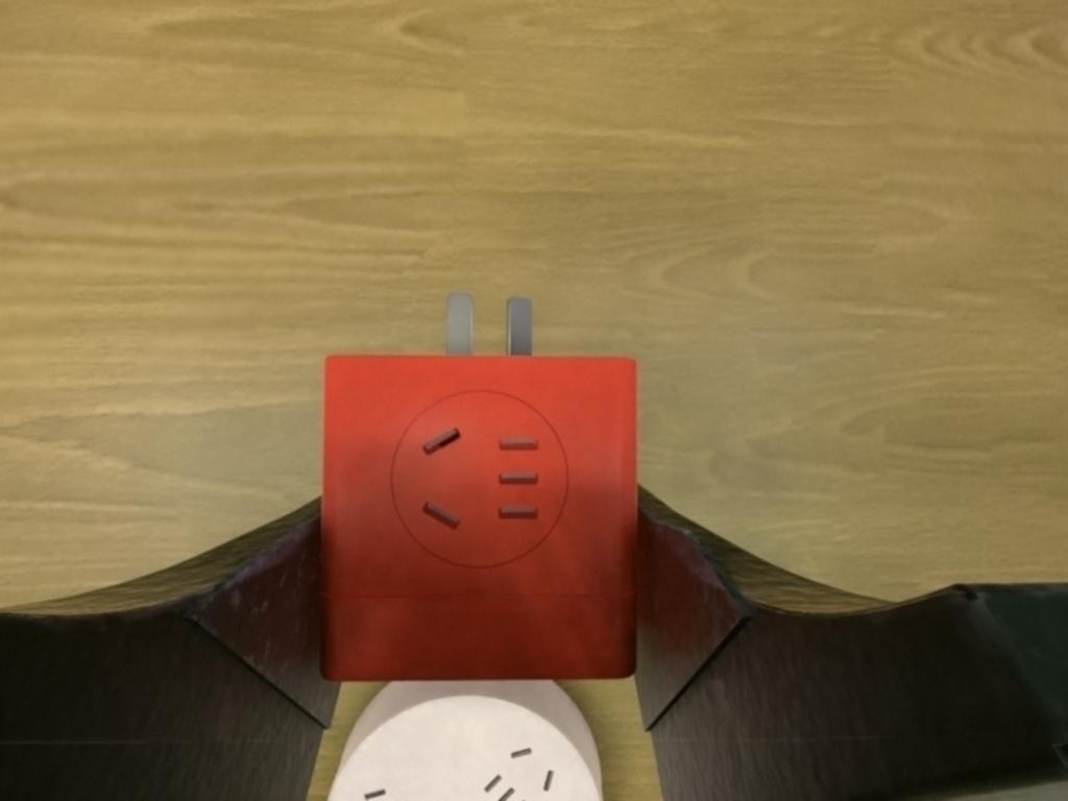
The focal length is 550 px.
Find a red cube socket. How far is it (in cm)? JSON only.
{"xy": [522, 550], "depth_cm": 10.1}
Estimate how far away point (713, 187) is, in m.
0.227
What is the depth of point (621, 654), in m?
0.102
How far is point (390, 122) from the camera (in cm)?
22.3
